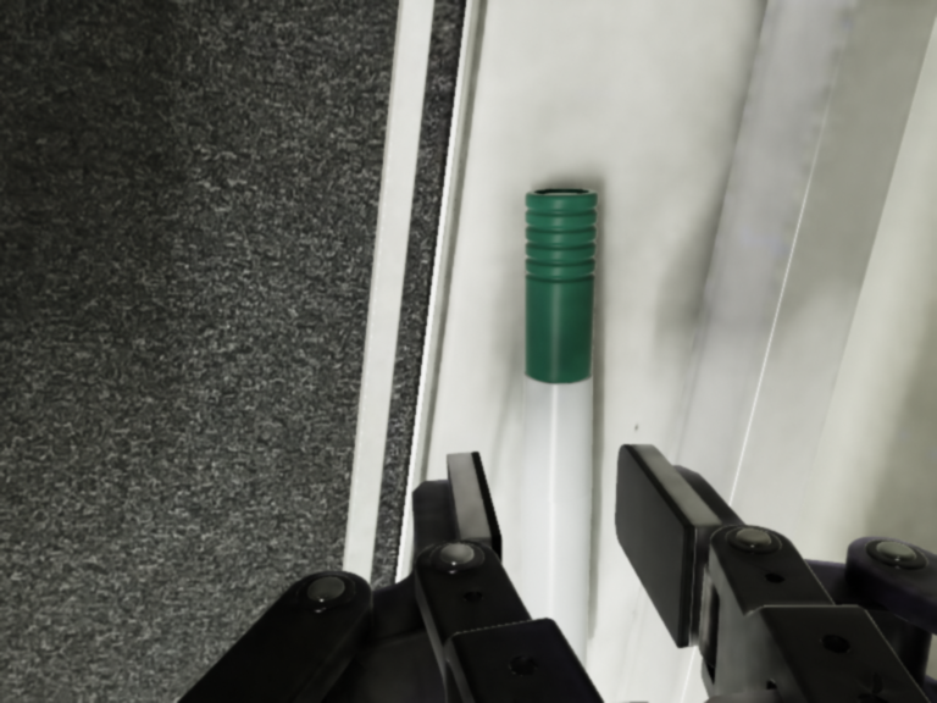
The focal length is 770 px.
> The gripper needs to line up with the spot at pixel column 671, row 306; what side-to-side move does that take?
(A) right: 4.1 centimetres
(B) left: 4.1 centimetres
A
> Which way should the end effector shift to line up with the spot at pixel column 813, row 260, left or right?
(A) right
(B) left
A
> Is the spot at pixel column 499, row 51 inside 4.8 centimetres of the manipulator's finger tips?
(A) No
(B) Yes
A
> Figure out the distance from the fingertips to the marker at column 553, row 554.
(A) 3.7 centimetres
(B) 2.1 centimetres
A
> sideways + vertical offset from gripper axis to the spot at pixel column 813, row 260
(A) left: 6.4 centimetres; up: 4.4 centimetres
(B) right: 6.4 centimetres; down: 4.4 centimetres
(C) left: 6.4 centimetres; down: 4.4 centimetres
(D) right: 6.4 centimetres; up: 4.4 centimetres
D
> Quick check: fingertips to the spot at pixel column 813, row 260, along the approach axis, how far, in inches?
0.8 inches
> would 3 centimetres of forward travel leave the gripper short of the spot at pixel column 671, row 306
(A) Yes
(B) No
A
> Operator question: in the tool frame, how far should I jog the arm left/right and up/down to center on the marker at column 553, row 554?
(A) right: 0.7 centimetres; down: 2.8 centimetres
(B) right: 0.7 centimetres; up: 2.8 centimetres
A
